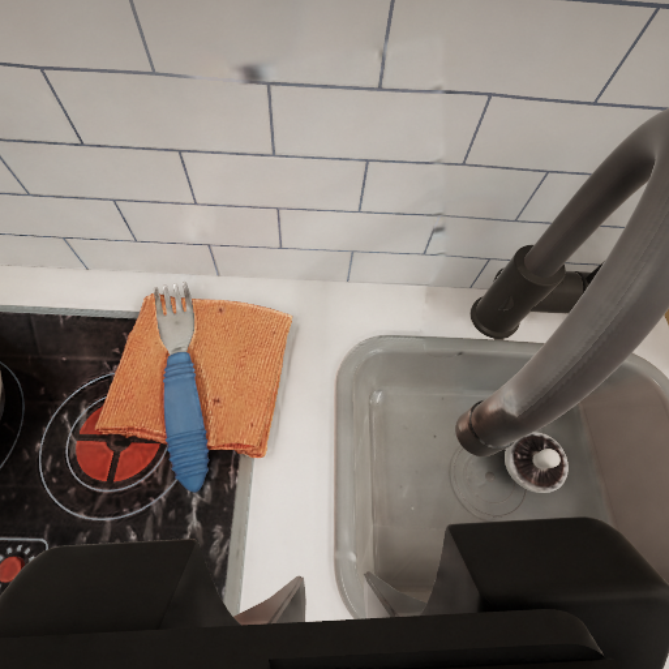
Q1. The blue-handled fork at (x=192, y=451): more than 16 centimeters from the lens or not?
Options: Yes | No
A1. Yes

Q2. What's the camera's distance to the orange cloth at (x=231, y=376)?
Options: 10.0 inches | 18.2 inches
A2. 10.0 inches

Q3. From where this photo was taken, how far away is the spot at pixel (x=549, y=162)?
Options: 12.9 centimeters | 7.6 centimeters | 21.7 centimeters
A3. 21.7 centimeters

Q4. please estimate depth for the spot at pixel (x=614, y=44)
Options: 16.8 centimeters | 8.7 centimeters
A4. 16.8 centimeters

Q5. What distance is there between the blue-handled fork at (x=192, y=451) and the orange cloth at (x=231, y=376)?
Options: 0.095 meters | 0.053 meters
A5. 0.053 meters

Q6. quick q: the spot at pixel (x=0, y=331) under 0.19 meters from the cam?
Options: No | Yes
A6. No

